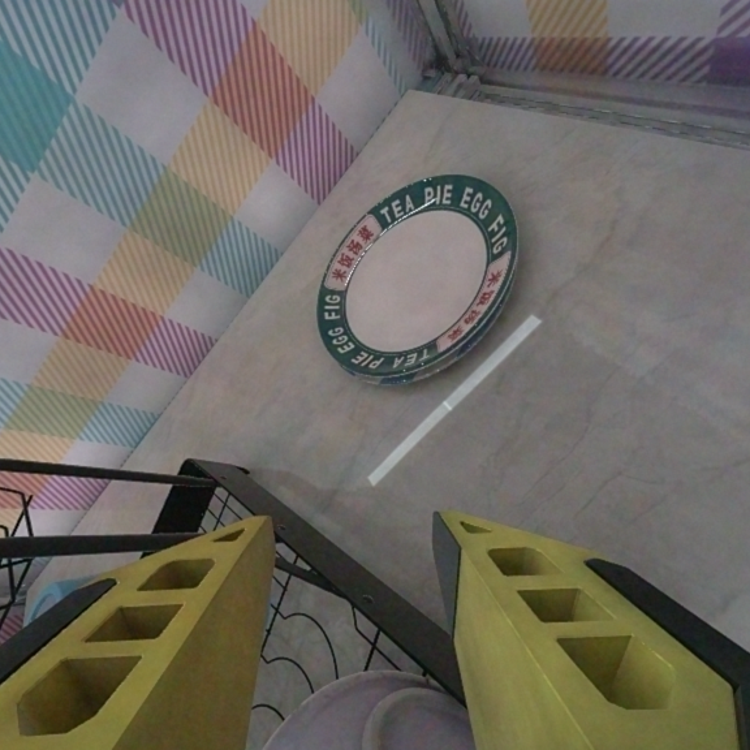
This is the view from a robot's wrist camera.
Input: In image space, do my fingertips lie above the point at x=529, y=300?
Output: No
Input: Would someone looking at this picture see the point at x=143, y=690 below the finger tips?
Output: Yes
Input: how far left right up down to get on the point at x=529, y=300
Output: Right 135 mm / up 28 mm
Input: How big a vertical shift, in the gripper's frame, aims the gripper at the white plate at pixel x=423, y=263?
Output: Up 50 mm
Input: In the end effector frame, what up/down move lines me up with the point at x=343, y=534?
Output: Down 166 mm
